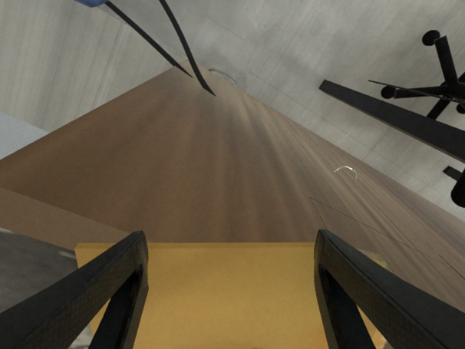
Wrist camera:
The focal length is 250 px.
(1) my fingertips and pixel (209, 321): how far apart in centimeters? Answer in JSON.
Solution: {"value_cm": 7.7}
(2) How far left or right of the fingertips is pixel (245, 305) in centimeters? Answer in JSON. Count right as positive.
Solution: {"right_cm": 0.8}
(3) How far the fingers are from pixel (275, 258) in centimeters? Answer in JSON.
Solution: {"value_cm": 3.8}
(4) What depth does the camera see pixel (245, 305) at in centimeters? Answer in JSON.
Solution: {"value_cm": 13.6}
